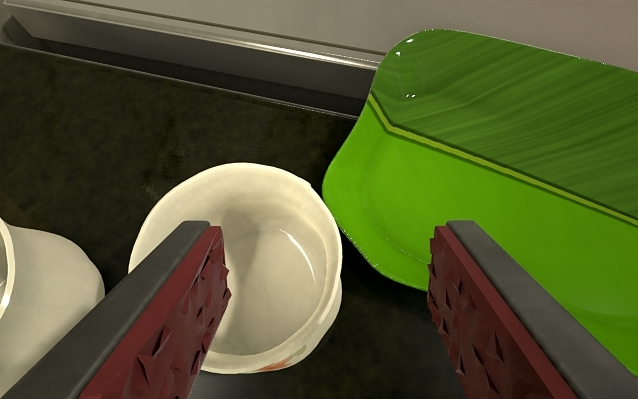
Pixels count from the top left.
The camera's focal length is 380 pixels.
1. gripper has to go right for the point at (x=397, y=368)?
Yep
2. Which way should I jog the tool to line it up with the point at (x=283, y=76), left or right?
left
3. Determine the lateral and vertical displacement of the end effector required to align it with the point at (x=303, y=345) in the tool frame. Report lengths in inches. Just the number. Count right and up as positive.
(0, -2)
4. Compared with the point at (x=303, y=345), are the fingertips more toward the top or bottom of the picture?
Top
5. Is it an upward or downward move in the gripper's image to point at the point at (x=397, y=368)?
down
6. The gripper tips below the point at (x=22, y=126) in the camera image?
Yep
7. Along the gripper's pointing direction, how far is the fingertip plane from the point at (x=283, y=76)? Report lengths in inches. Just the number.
9
